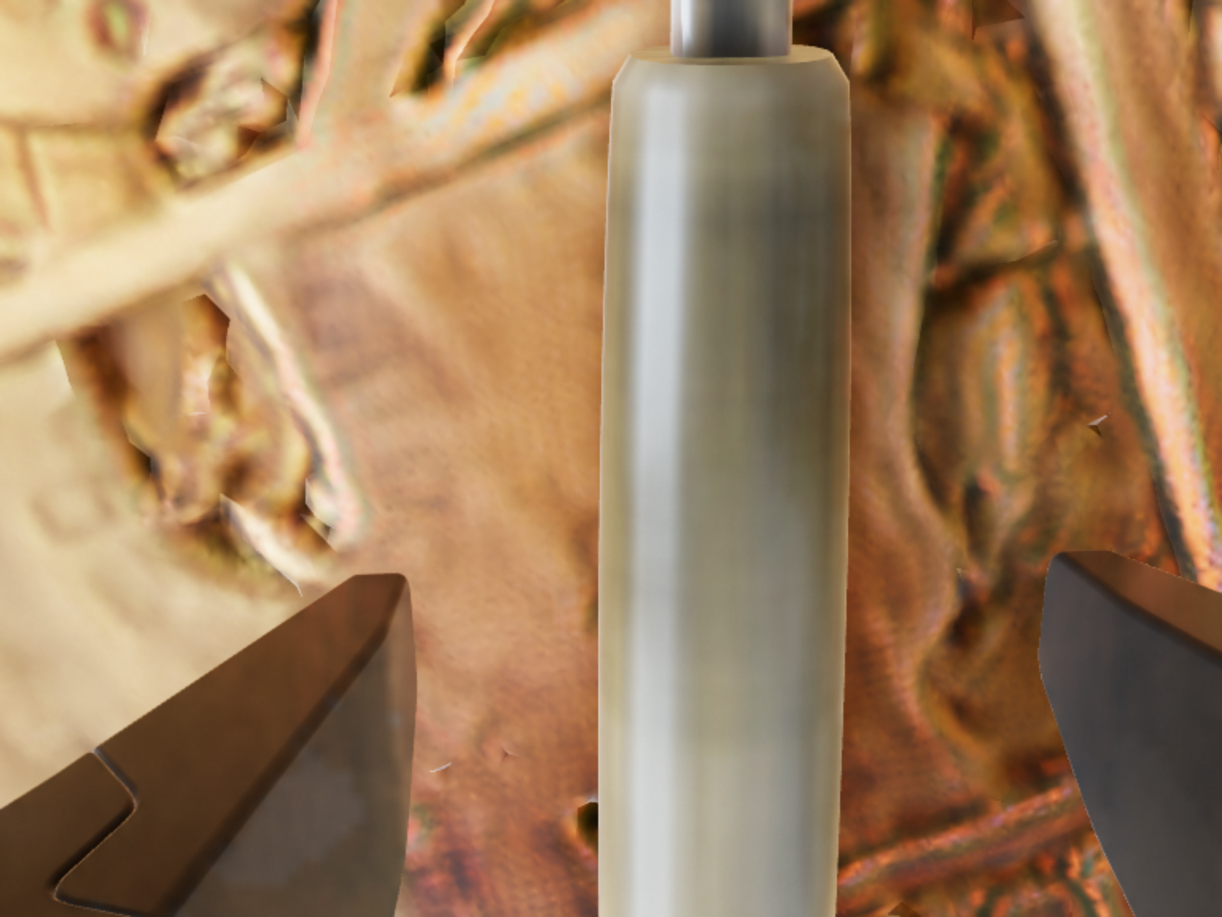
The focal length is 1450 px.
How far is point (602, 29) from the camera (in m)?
0.112
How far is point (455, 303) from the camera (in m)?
0.118
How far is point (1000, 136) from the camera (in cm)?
11.8
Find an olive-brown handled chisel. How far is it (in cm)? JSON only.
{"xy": [761, 753], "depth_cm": 11.6}
